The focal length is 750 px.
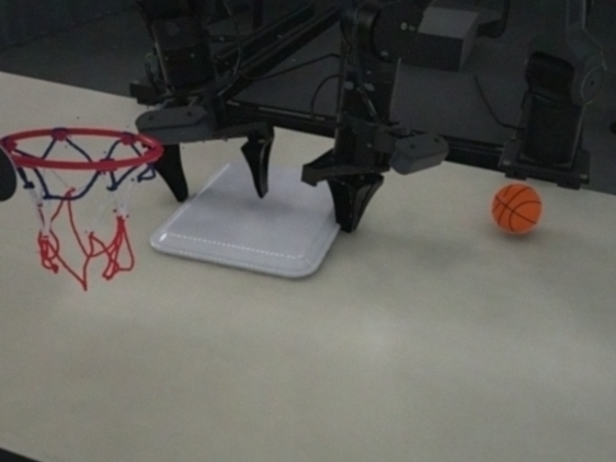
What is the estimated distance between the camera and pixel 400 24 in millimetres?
767

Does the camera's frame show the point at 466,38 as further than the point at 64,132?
Yes

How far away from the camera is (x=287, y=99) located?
132.4cm

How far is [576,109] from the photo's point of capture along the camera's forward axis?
1.00 m

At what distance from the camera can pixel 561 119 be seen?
1.00m

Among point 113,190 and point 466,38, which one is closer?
point 113,190

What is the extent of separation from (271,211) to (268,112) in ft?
1.42

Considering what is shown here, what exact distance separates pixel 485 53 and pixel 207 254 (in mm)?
1079

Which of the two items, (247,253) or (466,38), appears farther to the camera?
(466,38)

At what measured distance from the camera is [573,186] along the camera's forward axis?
1017 mm

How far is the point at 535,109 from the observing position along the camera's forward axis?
1.02 metres

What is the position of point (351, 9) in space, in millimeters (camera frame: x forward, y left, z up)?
(789, -46, 230)

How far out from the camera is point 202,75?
82.8cm

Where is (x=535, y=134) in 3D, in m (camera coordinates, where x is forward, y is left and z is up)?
(1.027, -0.314, 0.133)

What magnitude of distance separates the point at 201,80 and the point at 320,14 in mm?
1047

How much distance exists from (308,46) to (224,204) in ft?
2.73

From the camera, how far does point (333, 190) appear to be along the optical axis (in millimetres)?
864
